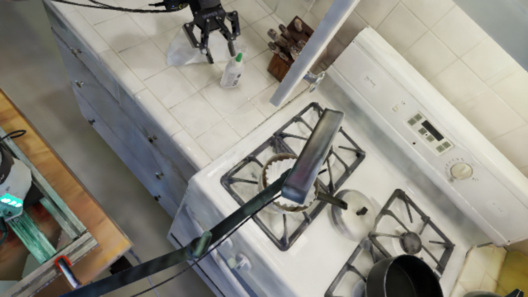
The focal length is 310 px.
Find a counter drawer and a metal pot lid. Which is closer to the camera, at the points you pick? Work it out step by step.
Counter drawer: at (91, 87), depth ≈ 112.1 cm
Metal pot lid: at (363, 209), depth ≈ 88.8 cm
Comparison: 88.8 < 112.1
Answer: metal pot lid
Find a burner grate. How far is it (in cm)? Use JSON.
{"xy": [228, 177], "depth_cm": 80.9}
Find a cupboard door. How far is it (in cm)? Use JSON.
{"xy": [299, 67], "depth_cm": 33.9}
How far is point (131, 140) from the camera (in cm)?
117.4
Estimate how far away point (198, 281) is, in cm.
153.8
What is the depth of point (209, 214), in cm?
82.2
